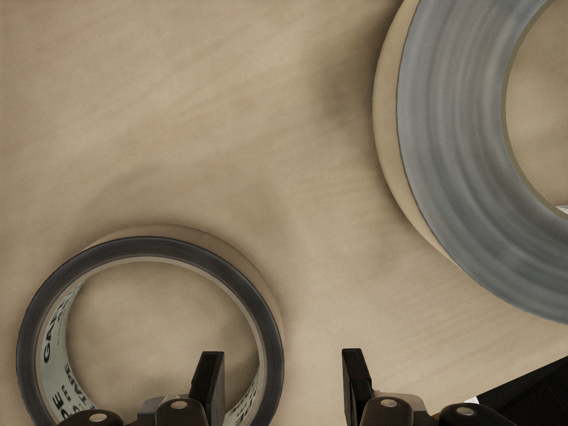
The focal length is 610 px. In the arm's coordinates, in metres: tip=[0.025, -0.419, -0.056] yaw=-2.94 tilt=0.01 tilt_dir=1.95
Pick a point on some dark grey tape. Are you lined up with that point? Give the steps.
Dark grey tape: pixel (47, 406)
Going straight down, the gripper lands at: (284, 368)
Error right in the picture ≈ -0.082 m
Error up in the picture ≈ -0.014 m
Picture right, in the arm's axes = (cos(yaw), sin(yaw)) = (cos(-2.94), sin(-2.94)) = (-0.980, -0.200)
Picture up, in the arm's axes = (-sin(yaw), cos(yaw)) = (0.200, -0.980)
Move = error right · picture right + error up · picture up = -0.082 · (-0.980, -0.200) + (-0.014) · (0.200, -0.980) = (0.078, 0.030) m
Target = tip + move = (0.025, -0.419) + (0.078, 0.030) = (0.103, -0.389) m
Length of the move = √(0.078² + 0.030²) = 0.084 m
Lined up (within 0.02 m)? 0.084 ≥ 0.02, so no
